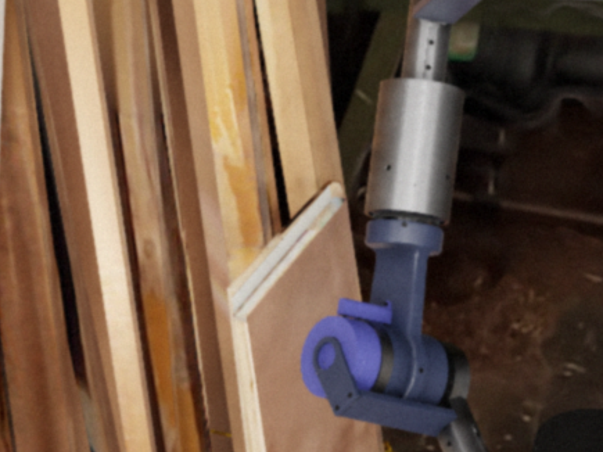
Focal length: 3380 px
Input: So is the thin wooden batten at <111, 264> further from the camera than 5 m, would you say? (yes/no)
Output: No.
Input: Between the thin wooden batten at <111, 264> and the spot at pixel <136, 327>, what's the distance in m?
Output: Approximately 0.09 m.
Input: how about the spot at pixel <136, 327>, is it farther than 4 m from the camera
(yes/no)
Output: No.
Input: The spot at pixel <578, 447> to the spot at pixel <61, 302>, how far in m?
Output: Approximately 0.63 m.
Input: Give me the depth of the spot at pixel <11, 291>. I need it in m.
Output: Approximately 3.40 m.
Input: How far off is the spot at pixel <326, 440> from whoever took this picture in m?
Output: Approximately 3.54 m.
